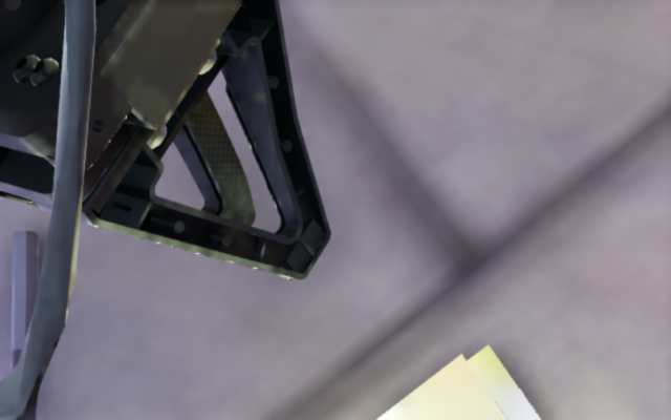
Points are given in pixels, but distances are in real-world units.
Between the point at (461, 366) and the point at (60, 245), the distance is 0.186 metres.
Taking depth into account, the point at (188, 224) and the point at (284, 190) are 0.026 metres apart.
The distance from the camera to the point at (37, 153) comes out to 0.298 metres.
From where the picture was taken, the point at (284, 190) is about 0.378 metres away.
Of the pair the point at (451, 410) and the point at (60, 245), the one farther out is the point at (451, 410).
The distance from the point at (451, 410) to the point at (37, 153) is 0.145 metres.
